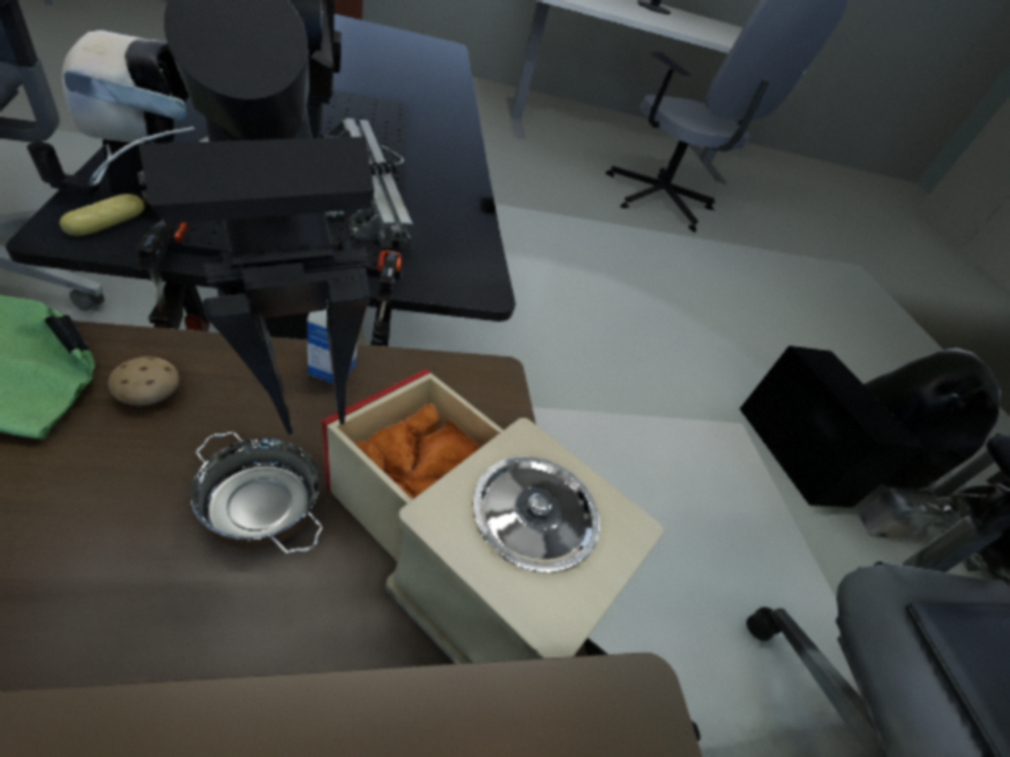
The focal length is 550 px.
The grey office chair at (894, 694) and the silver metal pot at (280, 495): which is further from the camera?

the grey office chair

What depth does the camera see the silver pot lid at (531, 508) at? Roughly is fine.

roughly 0.40 metres

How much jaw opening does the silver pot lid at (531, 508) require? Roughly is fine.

roughly 0.10 metres

